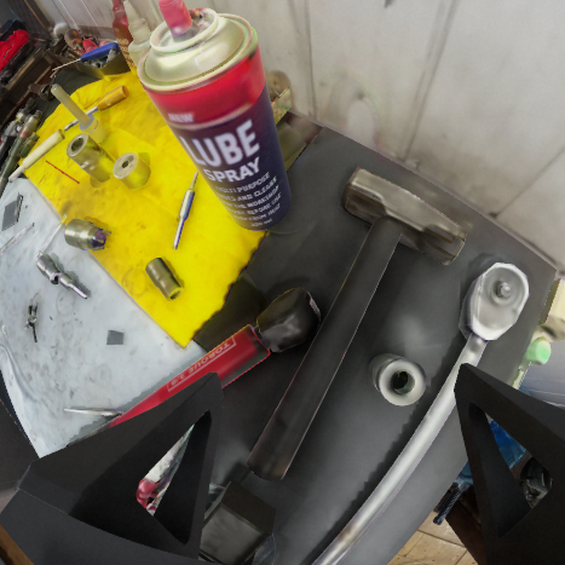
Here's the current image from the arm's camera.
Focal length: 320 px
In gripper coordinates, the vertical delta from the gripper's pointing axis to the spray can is 11.4 cm up.
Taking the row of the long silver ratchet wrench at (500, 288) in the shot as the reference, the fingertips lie below it.
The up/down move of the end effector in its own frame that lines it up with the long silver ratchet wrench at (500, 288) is 1.9 cm down.
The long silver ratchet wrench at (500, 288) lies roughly 17.2 cm from the fingertips.
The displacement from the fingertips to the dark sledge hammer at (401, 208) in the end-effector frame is 4.9 cm right, 3.2 cm up and 14.3 cm forward.
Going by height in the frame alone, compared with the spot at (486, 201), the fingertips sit lower.
